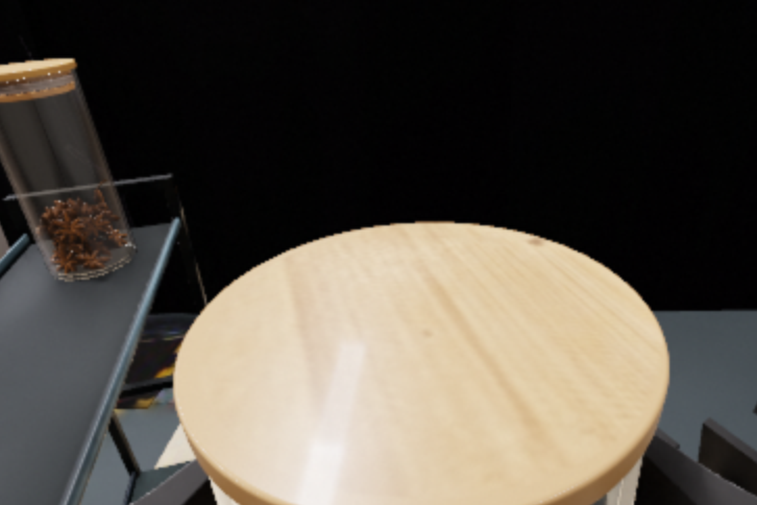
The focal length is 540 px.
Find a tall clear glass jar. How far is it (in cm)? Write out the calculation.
Pixel: (61, 224)
Edge pixels: (22, 79), (90, 277)
Span in the image = sqrt((90 - 22)^2 + (277 - 79)^2) = 209 px
Actual span ≈ 14.7 cm
Distance = focal length * actual span / span in the image = 540 * 14.7 / 209 = 38.0 cm
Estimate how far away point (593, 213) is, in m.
1.799
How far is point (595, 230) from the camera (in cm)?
182.8
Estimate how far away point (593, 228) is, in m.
1.824
